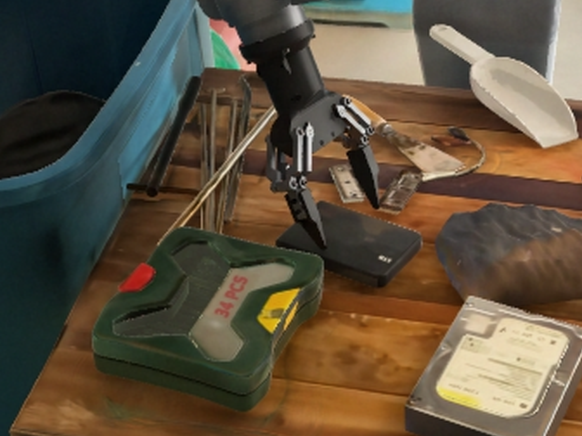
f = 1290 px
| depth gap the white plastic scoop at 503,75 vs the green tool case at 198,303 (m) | 0.38 |
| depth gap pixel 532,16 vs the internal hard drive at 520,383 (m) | 0.51 |
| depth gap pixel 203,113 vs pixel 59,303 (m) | 0.20 |
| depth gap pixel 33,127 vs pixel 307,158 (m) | 0.52 |
